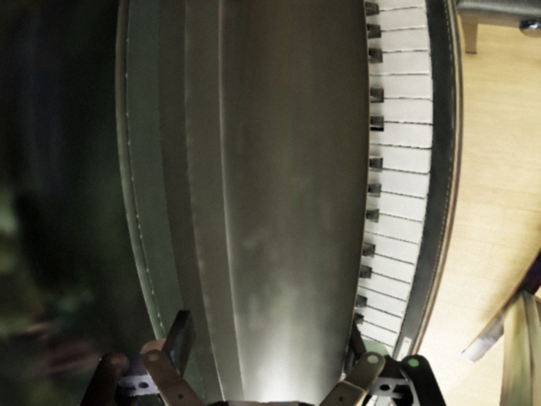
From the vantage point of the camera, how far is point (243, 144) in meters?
0.11

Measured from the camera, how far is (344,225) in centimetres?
10.1

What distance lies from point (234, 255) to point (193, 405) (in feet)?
0.25

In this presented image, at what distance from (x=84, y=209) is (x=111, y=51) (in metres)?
0.20

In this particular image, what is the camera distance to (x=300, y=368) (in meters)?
0.12

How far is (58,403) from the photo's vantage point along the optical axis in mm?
248

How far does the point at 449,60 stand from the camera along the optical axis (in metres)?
0.21

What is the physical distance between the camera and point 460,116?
0.26m

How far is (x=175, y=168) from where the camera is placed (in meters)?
0.37

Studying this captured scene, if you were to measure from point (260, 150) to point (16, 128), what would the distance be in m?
0.29

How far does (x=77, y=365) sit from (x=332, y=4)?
46.1 cm

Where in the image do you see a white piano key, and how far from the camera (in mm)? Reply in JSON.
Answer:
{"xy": [379, 319], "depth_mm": 300}

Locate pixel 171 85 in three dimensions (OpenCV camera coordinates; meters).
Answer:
(-0.134, -0.159, 0.339)

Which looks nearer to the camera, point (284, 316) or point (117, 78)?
point (284, 316)

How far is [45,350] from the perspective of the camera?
0.24 meters

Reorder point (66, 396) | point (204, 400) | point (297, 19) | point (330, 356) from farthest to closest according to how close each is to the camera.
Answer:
point (204, 400) > point (66, 396) > point (330, 356) > point (297, 19)

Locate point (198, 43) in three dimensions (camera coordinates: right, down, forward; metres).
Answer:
(-0.096, -0.211, 0.321)

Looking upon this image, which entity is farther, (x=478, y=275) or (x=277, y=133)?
(x=478, y=275)
